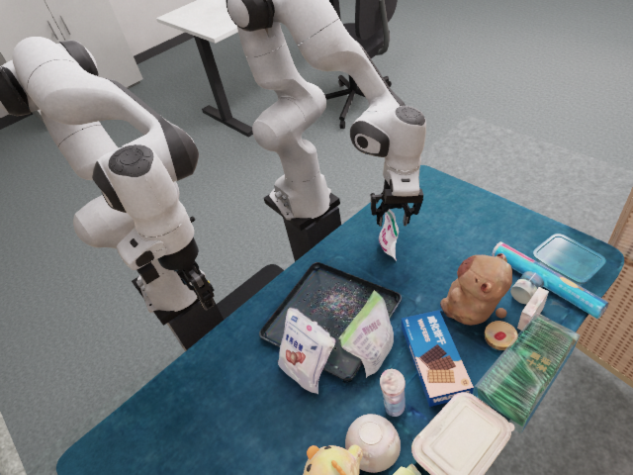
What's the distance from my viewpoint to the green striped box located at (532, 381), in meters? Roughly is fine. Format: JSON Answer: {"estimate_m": 0.97}
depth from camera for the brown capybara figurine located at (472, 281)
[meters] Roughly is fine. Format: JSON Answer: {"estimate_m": 1.07}
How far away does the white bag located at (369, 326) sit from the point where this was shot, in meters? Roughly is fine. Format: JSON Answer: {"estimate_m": 1.08}
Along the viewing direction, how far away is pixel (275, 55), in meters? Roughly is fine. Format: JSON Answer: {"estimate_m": 1.17}
